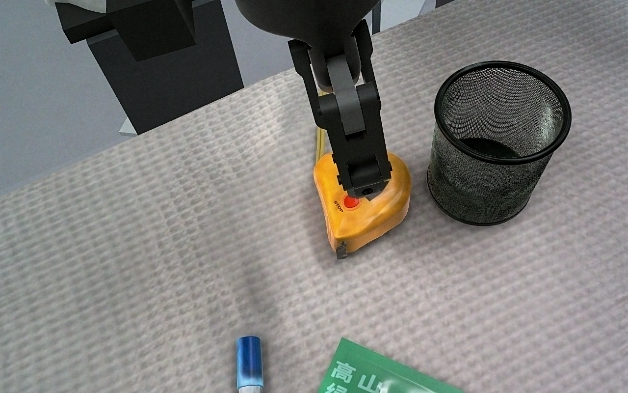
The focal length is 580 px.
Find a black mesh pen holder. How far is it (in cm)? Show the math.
Pixel: (502, 192)
Endpoints: (443, 212), (530, 66)
Size in pixels = sqrt((530 - 443)^2 + (212 - 66)^2) = 170 px
Real size ≈ 11.9 cm
Depth = focal length * real size / size in pixels = 580 * 11.9 / 170 = 40.6 cm
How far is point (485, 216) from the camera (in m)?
0.42
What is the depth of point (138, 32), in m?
0.22
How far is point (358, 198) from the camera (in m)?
0.33
